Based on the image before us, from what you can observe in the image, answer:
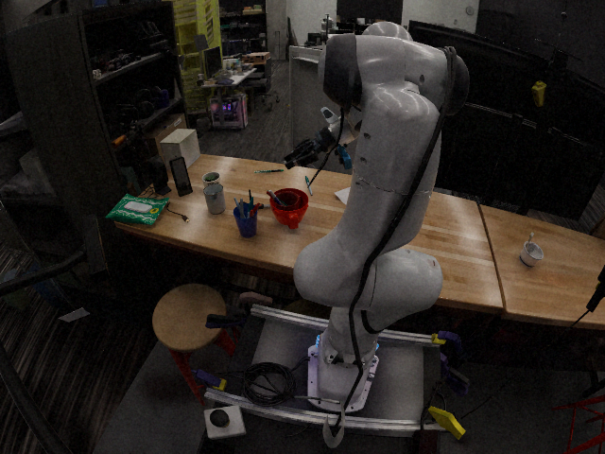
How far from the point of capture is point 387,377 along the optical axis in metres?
0.652

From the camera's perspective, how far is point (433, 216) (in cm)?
107.8

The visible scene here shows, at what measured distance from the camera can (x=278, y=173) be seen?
50.47 inches

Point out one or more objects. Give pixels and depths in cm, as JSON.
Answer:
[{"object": "speaker", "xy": [177, 169], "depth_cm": 107.7}, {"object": "large bright red cup", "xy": [281, 215], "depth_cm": 96.9}, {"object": "stool", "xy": [173, 326], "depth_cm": 103.4}]

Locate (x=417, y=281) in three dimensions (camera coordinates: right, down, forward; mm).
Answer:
(177, 84, 414)

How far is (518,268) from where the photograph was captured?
2.834 feet

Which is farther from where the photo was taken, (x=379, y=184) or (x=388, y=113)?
(x=379, y=184)

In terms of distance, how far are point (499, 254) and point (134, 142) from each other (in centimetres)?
212.0

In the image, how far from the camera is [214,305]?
3.676 ft

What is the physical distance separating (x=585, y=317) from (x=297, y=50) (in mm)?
2602

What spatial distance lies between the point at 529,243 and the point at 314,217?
0.875 metres

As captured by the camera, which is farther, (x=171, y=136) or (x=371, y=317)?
(x=171, y=136)

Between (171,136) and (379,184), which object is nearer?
(379,184)

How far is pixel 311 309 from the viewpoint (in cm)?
111.2

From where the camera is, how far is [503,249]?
0.938m

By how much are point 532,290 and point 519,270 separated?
10.1 cm

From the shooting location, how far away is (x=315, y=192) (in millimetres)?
1175

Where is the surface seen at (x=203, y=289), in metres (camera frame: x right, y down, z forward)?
(-0.429, 0.273, 1.179)
